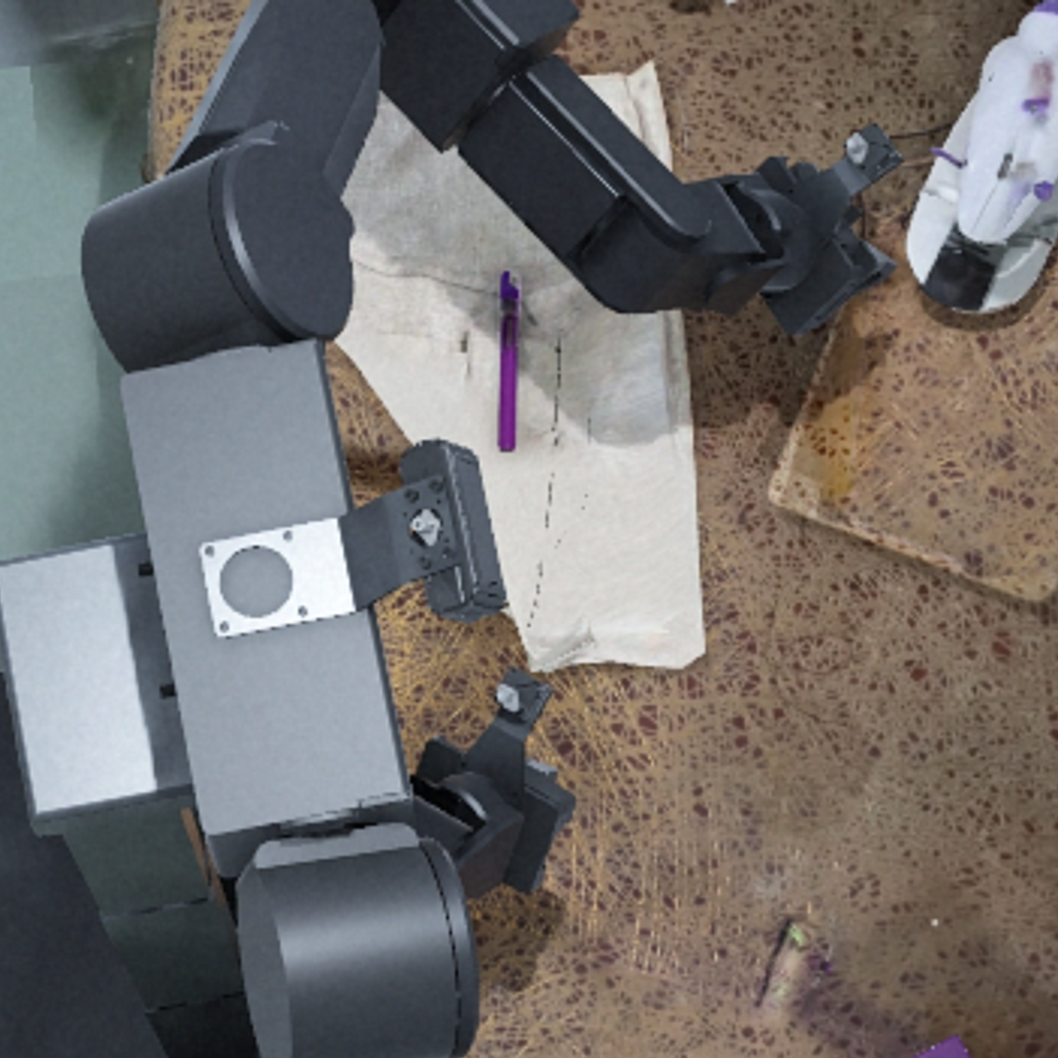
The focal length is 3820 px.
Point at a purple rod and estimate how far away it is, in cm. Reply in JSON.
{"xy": [507, 296], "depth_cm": 273.0}
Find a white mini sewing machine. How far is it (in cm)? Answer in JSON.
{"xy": [1005, 215], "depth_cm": 255.4}
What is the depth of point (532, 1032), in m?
2.621
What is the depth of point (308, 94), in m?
2.211
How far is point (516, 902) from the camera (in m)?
2.644
